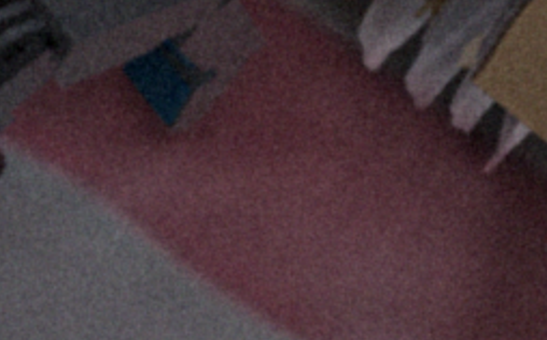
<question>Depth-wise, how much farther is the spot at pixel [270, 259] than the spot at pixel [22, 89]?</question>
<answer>Roughly 14.5 centimeters.</answer>
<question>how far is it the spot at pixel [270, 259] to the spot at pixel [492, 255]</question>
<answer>Roughly 6.7 centimeters.</answer>
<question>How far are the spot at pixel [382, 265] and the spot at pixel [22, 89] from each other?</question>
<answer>Roughly 17.7 centimeters.</answer>
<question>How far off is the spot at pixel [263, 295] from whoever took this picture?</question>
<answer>Roughly 75.5 centimeters.</answer>
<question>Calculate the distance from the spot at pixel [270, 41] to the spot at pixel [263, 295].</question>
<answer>Roughly 7.7 centimeters.</answer>
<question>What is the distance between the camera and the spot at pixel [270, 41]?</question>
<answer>Roughly 76.0 centimeters.</answer>
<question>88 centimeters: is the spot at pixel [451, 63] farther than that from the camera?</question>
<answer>No.</answer>
